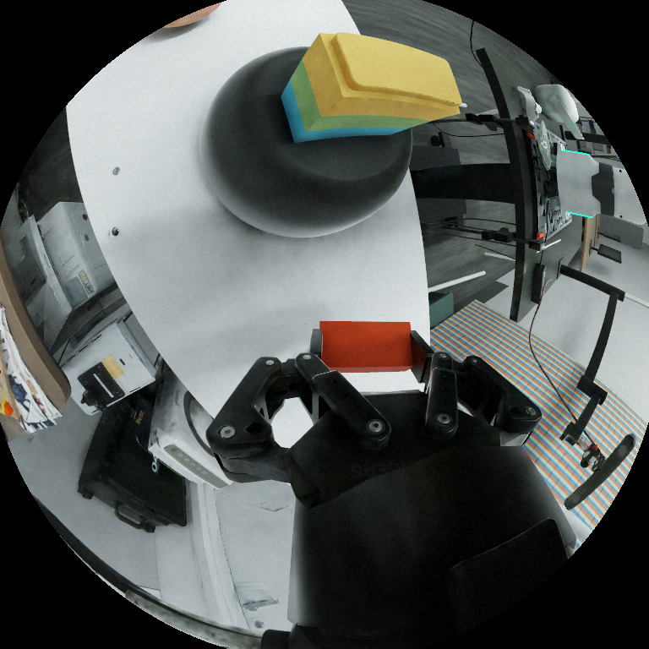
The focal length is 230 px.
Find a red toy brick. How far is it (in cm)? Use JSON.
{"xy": [344, 353], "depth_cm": 14.9}
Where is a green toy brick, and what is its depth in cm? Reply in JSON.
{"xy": [301, 91], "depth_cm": 6.4}
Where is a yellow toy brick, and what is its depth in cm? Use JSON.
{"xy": [348, 83], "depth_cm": 4.6}
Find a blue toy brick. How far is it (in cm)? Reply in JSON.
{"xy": [288, 92], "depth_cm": 7.2}
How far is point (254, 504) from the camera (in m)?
0.857
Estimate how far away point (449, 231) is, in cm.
131.8
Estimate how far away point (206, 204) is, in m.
0.147
